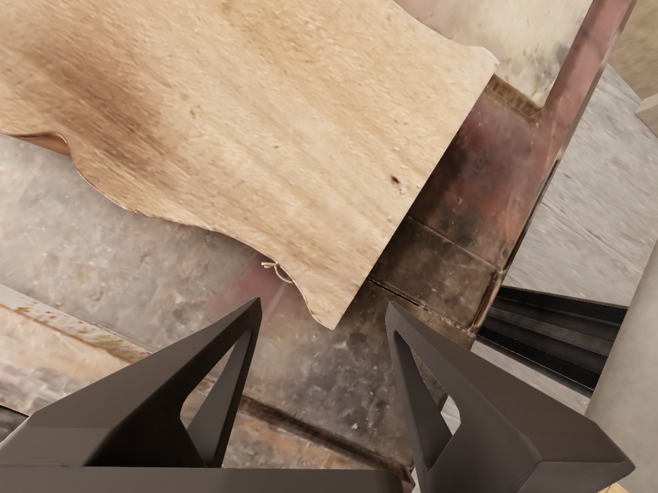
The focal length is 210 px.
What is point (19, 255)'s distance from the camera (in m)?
0.127

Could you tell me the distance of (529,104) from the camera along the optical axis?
0.536 feet

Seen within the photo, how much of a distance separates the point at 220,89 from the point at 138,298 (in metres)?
0.132

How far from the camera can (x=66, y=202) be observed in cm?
13.0

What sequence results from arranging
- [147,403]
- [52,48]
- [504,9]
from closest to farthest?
[147,403] → [52,48] → [504,9]

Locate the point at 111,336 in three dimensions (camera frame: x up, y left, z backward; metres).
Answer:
(-0.056, 0.135, -0.132)

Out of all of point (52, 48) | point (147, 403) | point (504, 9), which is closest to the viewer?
point (147, 403)

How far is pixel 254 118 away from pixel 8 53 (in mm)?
110

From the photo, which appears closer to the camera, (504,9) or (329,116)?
(329,116)

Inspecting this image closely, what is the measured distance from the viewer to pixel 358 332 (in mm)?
150

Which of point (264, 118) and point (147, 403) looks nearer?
point (147, 403)

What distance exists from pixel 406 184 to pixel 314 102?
6.7 centimetres

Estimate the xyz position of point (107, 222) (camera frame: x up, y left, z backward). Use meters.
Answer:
(0.015, 0.136, -0.133)

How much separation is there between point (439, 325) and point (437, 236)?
67 mm

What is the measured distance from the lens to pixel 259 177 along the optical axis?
0.114 meters

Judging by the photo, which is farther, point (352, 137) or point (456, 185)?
point (456, 185)

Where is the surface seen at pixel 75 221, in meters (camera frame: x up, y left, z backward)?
(0.015, 0.153, -0.131)

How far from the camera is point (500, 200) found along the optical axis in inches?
6.55

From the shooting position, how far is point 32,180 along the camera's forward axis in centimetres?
12.9

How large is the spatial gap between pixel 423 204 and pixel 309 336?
4.97 inches

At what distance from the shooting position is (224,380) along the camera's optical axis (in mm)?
88

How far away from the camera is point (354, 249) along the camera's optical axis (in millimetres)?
121

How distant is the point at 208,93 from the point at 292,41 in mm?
51
